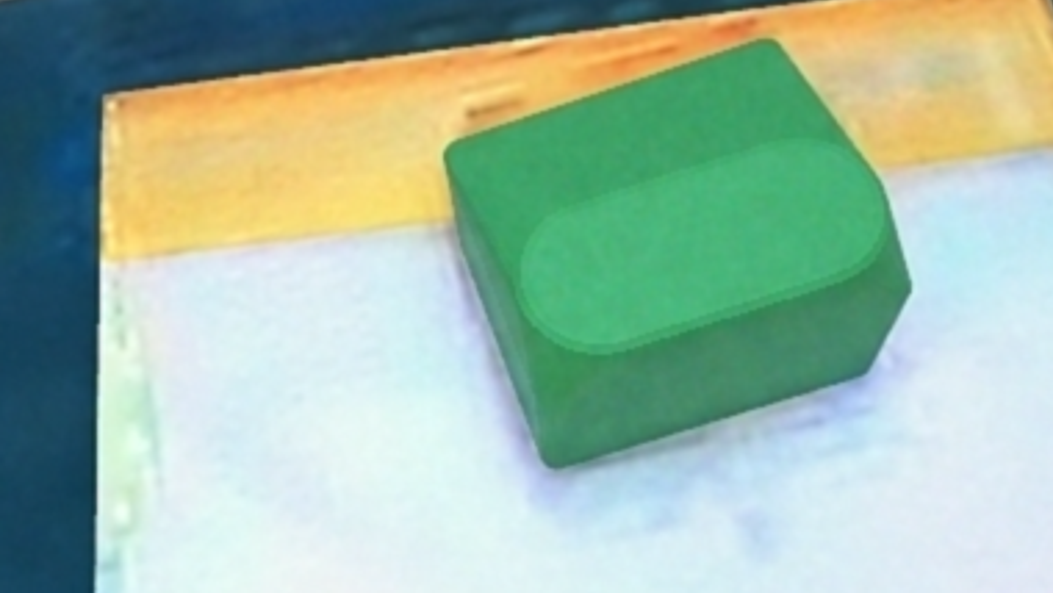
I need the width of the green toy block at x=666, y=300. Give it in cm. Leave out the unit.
7.2
